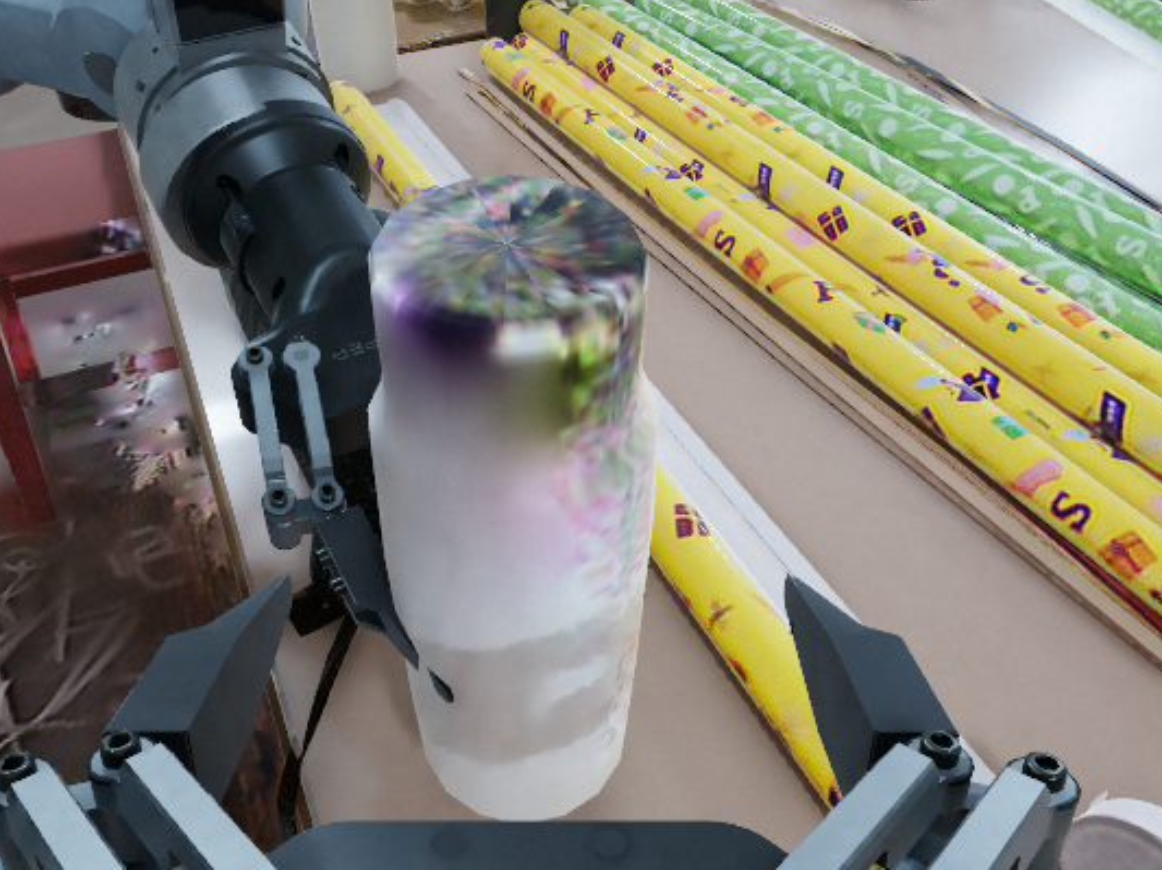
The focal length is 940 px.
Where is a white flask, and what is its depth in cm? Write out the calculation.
Location: (565, 511)
Edge pixels: (377, 497), (654, 497)
Size in pixels = 654 − 377 = 277 px
Real size ≈ 6.4 cm
Distance from the camera = focal length × real size ÷ size in pixels = 940 × 6.4 ÷ 277 = 21.7 cm
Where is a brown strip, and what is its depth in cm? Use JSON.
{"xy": [984, 506], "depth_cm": 45.5}
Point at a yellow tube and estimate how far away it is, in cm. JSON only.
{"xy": [925, 282], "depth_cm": 52.5}
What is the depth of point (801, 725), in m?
0.35
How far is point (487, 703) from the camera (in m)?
0.25
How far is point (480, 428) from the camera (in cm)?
18.7
